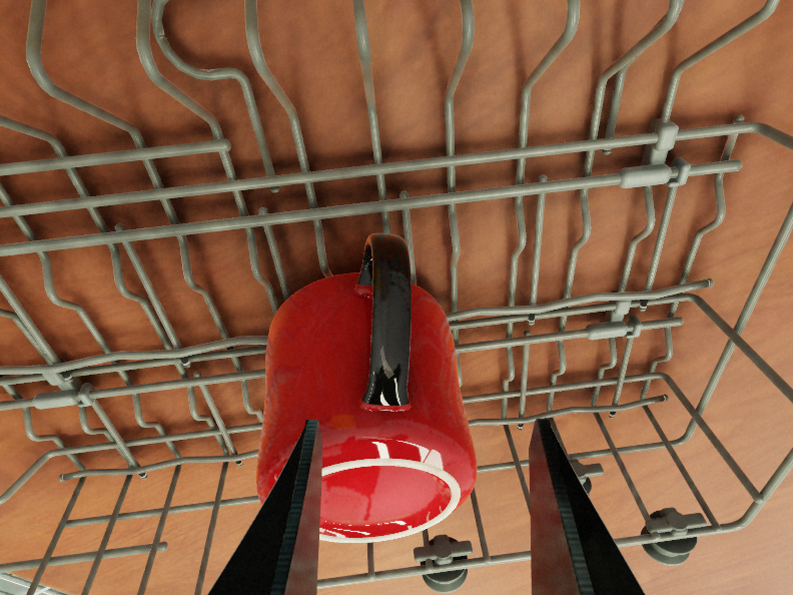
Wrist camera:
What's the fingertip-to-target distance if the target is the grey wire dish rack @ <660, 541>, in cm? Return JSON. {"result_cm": 18.7}
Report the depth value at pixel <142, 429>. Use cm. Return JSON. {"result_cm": 29.4}
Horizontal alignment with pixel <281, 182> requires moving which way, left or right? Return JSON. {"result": "left"}
